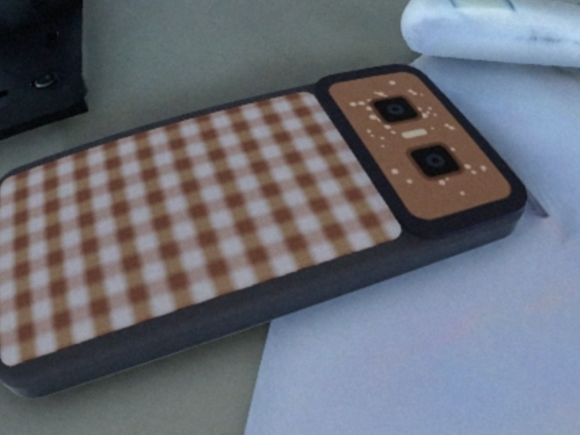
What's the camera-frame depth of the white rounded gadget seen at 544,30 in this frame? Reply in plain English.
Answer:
The camera sees the white rounded gadget seen at 544,30 at a depth of 19.8 cm.
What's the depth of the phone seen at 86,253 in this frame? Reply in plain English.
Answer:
The camera sees the phone seen at 86,253 at a depth of 13.7 cm.
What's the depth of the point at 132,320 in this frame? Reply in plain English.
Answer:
The camera sees the point at 132,320 at a depth of 12.3 cm.
